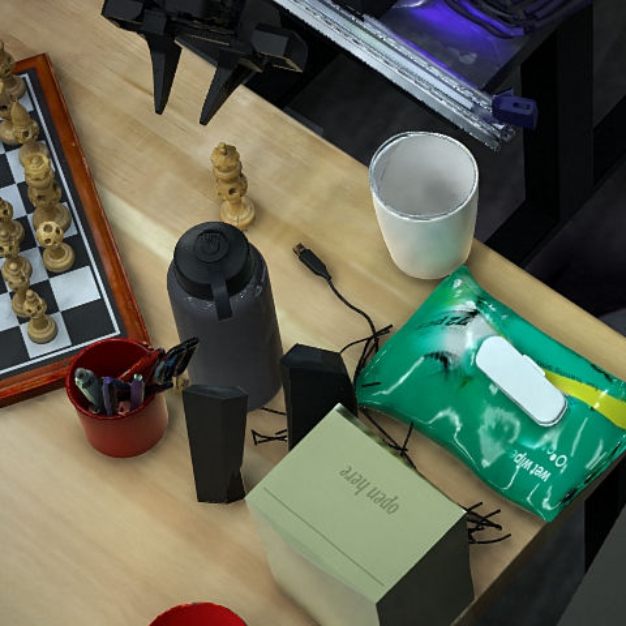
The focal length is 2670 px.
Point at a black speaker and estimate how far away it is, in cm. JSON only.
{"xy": [218, 406], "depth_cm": 226.4}
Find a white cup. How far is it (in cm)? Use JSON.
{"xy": [423, 238], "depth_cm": 243.3}
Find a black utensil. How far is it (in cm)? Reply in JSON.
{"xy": [180, 354], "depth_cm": 231.2}
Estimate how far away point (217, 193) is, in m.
2.582
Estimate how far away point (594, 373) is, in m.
2.410
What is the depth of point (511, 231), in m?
3.621
